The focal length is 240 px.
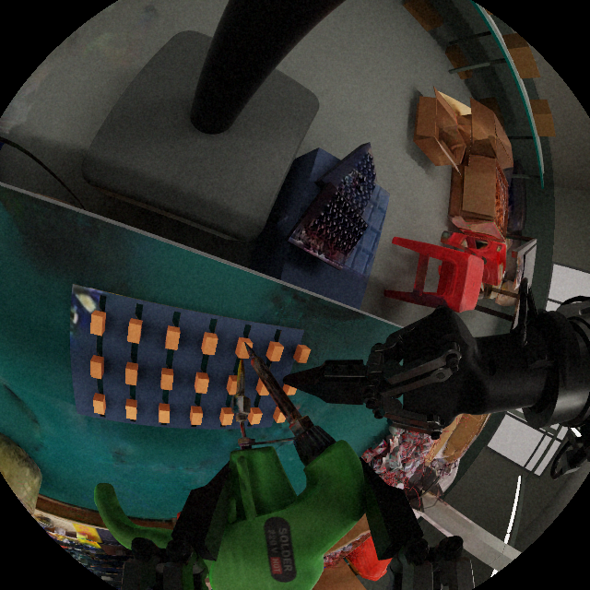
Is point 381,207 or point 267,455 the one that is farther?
point 381,207

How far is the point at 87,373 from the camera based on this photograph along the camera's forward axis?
4.16 inches

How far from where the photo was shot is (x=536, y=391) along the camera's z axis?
7.3cm

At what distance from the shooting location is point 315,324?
0.614 feet

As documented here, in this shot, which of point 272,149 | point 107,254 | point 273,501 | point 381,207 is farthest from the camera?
point 381,207

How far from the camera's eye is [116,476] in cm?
12.6

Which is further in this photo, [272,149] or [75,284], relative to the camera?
[272,149]

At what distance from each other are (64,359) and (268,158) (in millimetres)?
670

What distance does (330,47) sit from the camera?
2.555 ft

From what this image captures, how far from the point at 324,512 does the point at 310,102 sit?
905mm

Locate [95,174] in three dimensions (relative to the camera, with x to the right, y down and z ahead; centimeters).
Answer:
(-49.6, -29.9, 38.6)

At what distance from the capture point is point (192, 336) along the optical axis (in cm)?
13.9

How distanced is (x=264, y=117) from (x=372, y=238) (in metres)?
0.55

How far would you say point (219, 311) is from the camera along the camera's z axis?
147mm

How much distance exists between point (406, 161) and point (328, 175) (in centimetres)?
98.4

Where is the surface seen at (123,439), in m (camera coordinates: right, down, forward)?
(-0.135, 0.113, 0.127)

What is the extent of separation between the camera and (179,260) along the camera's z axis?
12.7cm

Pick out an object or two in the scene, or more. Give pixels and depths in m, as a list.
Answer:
- blue board panel (187, 348): 0.139 m
- green soldering gun (256, 526): 0.068 m
- red plastic stool (498, 249): 1.201 m
